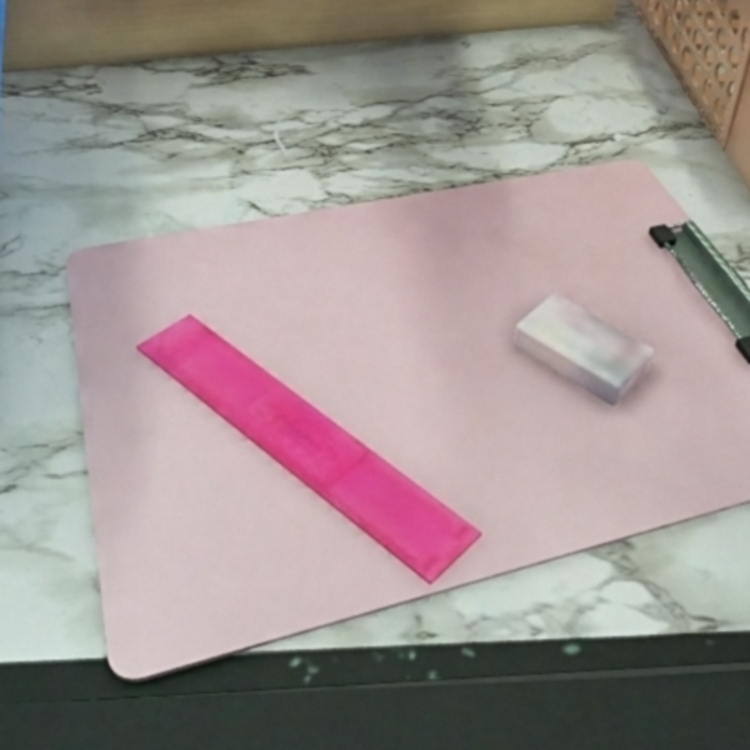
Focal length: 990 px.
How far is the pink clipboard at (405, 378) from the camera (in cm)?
44.3
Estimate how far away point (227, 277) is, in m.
0.460
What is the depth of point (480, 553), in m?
0.360
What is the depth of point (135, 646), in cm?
32.4
